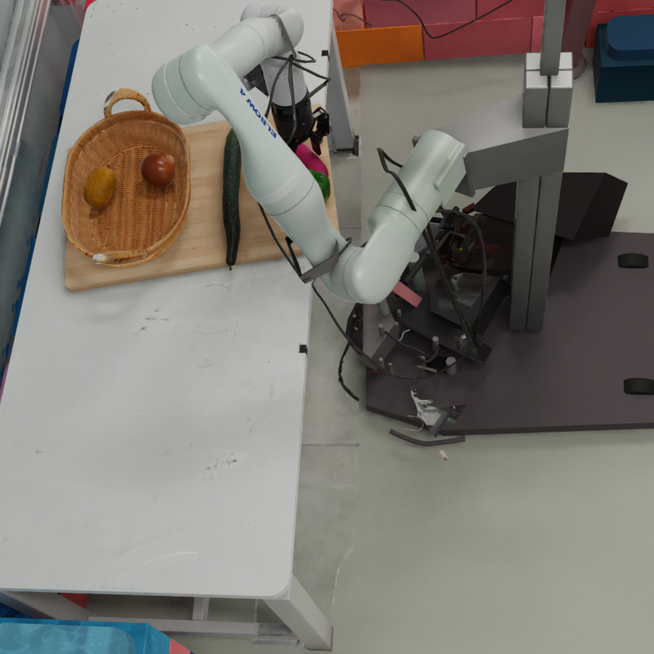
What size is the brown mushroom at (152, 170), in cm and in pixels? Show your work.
Physical size ≈ 7.0 cm
Endpoints: (140, 170), (174, 170)
Apparent size = 174 − 140 = 34 px
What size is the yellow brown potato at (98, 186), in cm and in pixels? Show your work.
Physical size ≈ 8.8 cm
Endpoints: (89, 206), (108, 169)
Apparent size = √((108 − 89)² + (206 − 169)²) = 42 px
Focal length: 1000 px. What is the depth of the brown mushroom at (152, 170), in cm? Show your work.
Distance = focal length × physical size ÷ apparent size = 1000 × 7.0 ÷ 34 = 205.9 cm
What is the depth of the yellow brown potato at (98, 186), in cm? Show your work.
Distance = focal length × physical size ÷ apparent size = 1000 × 8.8 ÷ 42 = 209.5 cm
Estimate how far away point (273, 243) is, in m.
2.001
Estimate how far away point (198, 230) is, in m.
2.040
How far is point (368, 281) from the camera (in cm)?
161.7
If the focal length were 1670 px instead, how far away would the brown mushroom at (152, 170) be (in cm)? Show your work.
Distance = focal length × physical size ÷ apparent size = 1670 × 7.0 ÷ 34 = 343.8 cm
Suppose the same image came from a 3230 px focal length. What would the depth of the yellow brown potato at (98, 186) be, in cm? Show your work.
Distance = focal length × physical size ÷ apparent size = 3230 × 8.8 ÷ 42 = 676.8 cm
